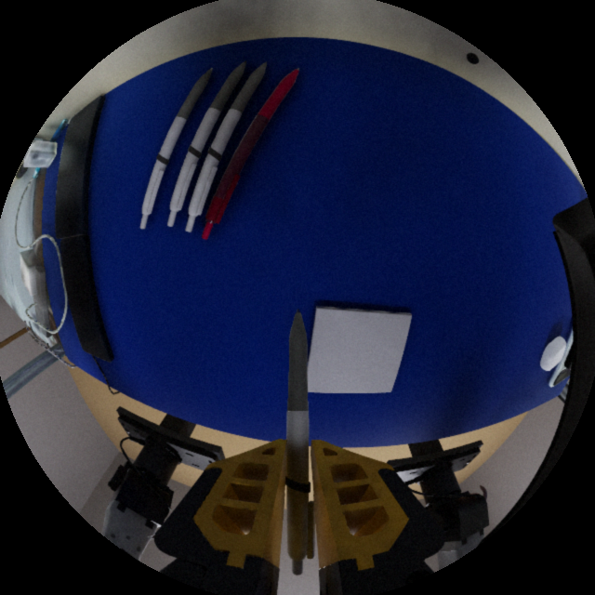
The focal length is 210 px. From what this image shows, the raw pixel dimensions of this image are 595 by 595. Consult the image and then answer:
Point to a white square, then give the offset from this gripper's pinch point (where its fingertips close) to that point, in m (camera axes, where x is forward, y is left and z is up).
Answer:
(371, 337), offset (0.073, -0.056, 0.037)

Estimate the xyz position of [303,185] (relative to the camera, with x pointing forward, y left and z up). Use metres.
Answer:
(0.127, -0.004, 0.074)

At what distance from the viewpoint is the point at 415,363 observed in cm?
16.4

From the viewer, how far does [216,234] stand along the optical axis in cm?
14.1

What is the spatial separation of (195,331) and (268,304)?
7.2 centimetres

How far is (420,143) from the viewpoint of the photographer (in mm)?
108

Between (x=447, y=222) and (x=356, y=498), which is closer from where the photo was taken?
(x=356, y=498)

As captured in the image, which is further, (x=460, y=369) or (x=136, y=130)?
(x=460, y=369)

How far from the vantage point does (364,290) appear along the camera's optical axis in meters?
0.147

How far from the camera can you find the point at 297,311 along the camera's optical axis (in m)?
0.116

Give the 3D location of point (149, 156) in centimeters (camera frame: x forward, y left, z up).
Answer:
(12.1, 12.7, 12.0)

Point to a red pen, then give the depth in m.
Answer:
[235,164], 0.115 m

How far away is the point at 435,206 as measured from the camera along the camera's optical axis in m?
0.122

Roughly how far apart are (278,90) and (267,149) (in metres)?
0.047

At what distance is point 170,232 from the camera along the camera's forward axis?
0.466ft

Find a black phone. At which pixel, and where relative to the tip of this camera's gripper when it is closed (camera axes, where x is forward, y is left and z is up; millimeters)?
(82, 262), offset (66, 240, 106)

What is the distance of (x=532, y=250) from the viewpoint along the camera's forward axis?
0.386ft

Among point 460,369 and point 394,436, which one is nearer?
point 460,369

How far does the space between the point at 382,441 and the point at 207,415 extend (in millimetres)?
211

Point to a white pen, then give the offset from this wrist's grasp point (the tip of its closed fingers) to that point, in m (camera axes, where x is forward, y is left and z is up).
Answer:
[214,150], offset (0.031, 0.056, 0.166)

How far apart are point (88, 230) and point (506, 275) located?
16.98 inches
